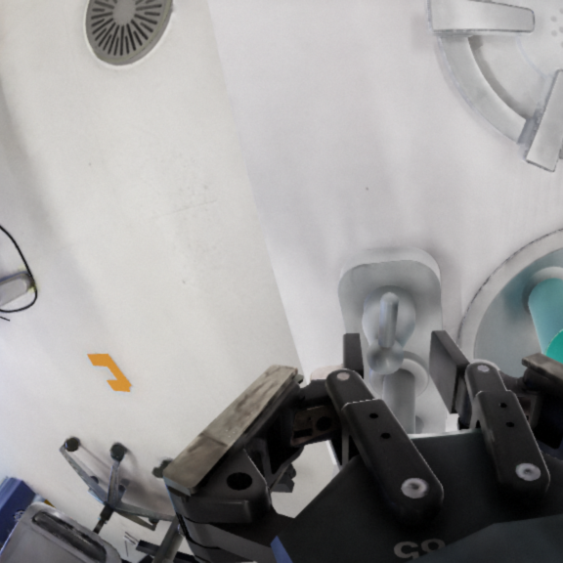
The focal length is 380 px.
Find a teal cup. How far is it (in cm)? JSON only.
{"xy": [552, 310], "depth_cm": 23.0}
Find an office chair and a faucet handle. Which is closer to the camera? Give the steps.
Office chair: pixel (39, 531), depth ≈ 90.8 cm
Faucet handle: pixel (380, 328), depth ≈ 16.5 cm
Compare the depths: 16.5 < 90.8
Closer: faucet handle
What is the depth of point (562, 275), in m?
0.261
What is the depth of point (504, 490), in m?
0.068
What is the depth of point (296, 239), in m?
0.219
